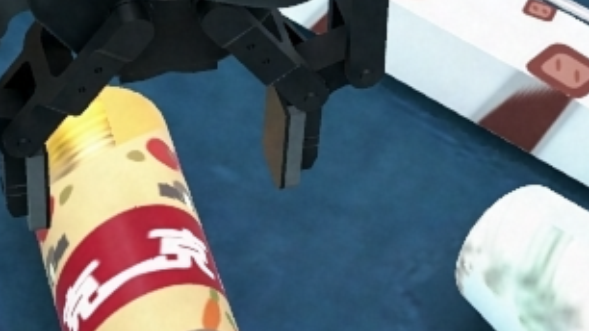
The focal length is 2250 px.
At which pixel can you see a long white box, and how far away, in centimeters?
[528, 74], 89.4 centimeters

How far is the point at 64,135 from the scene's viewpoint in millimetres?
832

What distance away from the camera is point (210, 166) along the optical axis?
2.962 feet

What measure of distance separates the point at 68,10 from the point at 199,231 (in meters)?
0.169

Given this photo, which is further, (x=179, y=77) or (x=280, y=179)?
(x=179, y=77)

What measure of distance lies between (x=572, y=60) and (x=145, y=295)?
222 mm

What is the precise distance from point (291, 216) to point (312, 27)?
0.108 metres

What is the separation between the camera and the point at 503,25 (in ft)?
2.993

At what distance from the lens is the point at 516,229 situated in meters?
0.818

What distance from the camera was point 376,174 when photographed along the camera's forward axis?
0.906 meters

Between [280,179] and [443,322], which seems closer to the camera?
[280,179]

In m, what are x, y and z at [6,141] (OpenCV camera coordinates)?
(-0.089, -0.007, 0.695)

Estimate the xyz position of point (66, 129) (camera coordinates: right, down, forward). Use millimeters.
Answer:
(-85, -13, 833)

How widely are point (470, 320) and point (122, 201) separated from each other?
0.477 ft

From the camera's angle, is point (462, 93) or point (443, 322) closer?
point (443, 322)

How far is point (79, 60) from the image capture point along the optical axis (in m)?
0.676

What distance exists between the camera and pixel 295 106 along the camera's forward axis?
721mm

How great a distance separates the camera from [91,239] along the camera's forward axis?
79.7cm
